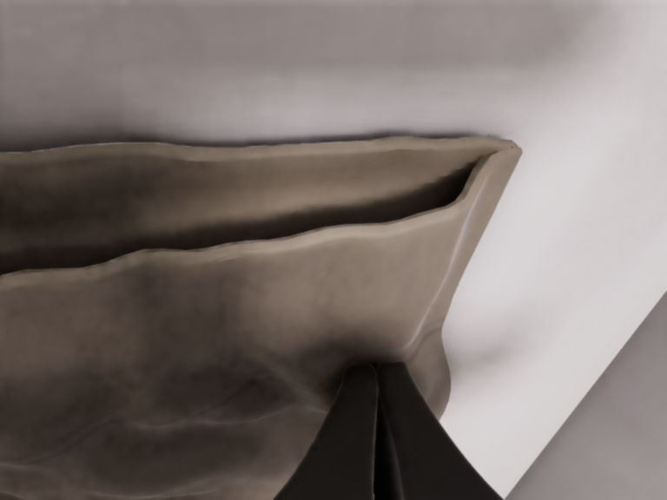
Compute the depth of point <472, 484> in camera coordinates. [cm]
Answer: 7.2cm.
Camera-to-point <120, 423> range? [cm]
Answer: 10.1cm.
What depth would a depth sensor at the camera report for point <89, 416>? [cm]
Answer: 9.7cm.
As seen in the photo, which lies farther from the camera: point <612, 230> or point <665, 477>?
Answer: Point <665, 477>.
